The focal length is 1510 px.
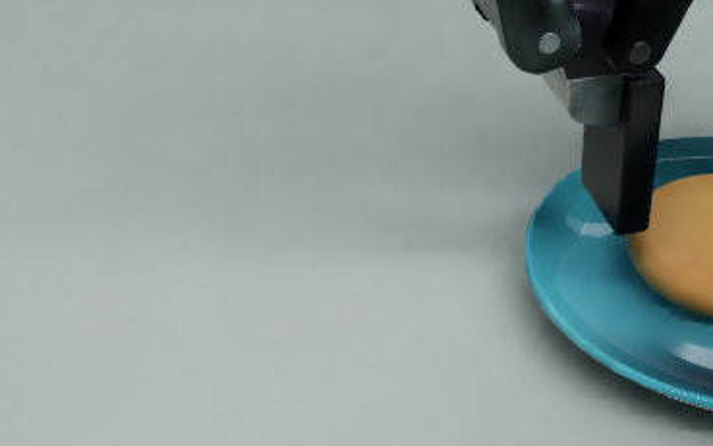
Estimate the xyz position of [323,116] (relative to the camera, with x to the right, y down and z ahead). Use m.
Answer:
(-0.009, -0.028, 0.394)

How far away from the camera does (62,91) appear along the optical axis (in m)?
0.41

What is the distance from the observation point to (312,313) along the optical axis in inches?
12.82

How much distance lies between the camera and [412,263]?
34.0 cm

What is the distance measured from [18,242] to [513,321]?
11.5 cm

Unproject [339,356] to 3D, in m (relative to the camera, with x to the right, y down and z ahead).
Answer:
(-0.004, 0.027, 0.314)

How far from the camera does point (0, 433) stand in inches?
11.67

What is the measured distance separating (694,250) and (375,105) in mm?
109

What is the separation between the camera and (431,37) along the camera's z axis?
0.43 metres

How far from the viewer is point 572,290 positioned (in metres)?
0.32

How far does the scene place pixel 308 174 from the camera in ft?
1.22

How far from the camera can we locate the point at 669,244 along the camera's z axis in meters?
0.32

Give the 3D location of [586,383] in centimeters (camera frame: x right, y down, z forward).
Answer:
(4.6, 3.2, 30.6)

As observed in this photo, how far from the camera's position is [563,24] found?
27.4cm
